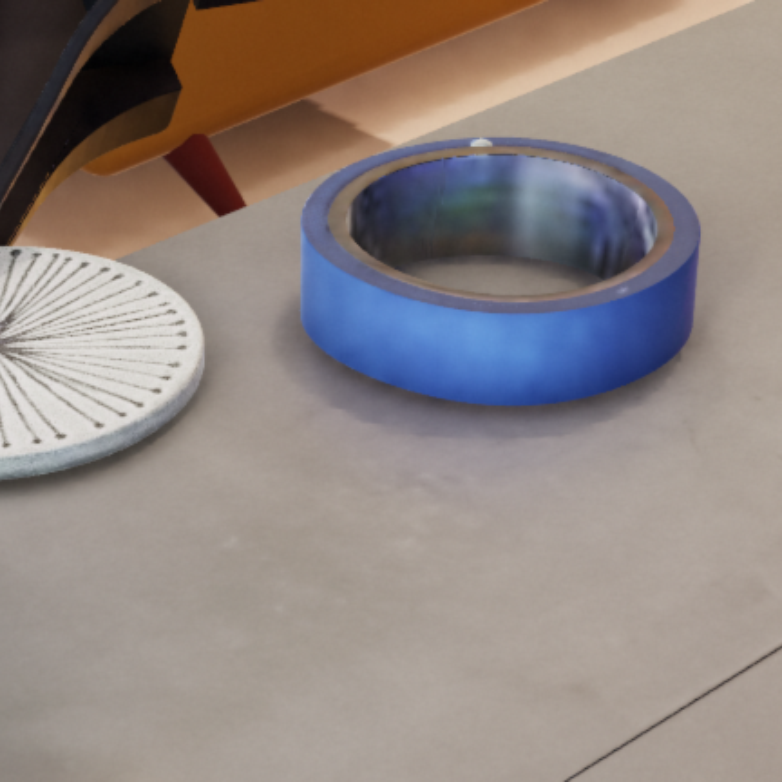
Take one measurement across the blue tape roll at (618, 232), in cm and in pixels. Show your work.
Actual span: about 9.3 cm
Opposite edges: (300, 271), (696, 271)
Span in the image = 696 - 300 = 396 px
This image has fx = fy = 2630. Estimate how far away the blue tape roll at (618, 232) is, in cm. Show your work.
Distance = focal length * actual span / span in the image = 2630 * 9.3 / 396 = 61.8 cm
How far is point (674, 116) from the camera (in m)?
0.74
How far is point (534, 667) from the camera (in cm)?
52.2
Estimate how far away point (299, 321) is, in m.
0.65
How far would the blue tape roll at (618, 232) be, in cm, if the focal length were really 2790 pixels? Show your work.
Distance = focal length * actual span / span in the image = 2790 * 9.3 / 396 = 65.5 cm
